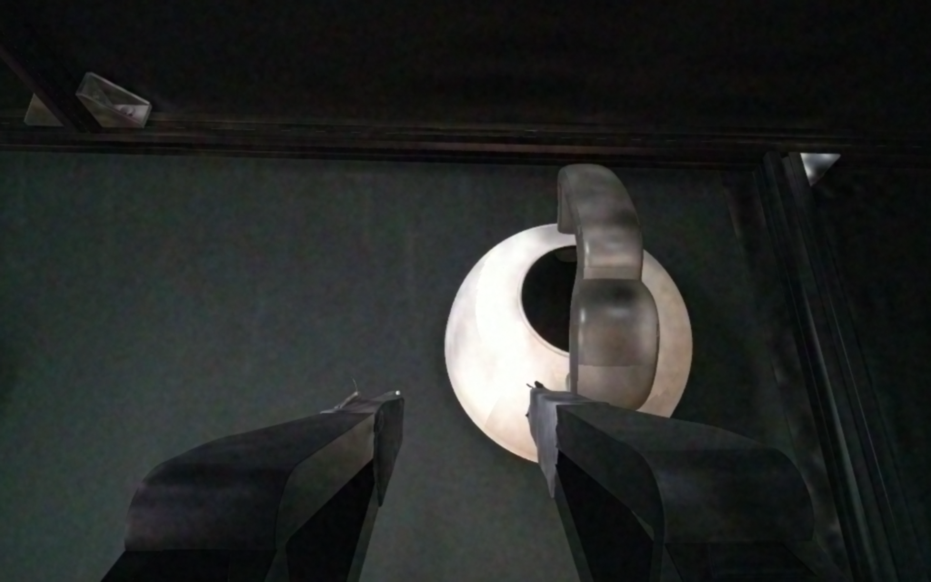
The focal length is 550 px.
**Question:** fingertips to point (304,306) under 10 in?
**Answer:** yep

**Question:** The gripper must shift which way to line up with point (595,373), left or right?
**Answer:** right

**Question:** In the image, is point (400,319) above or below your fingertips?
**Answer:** above

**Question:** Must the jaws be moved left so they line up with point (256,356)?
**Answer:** yep

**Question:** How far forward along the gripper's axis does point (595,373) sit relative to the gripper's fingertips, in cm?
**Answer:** 2.9 cm

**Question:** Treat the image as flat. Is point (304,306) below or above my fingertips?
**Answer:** above

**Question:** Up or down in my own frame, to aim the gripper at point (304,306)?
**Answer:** down

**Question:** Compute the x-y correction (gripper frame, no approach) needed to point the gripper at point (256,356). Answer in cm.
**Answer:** 11.2 cm left; 5.1 cm down

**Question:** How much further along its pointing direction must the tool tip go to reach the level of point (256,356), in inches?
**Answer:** 5.4 in

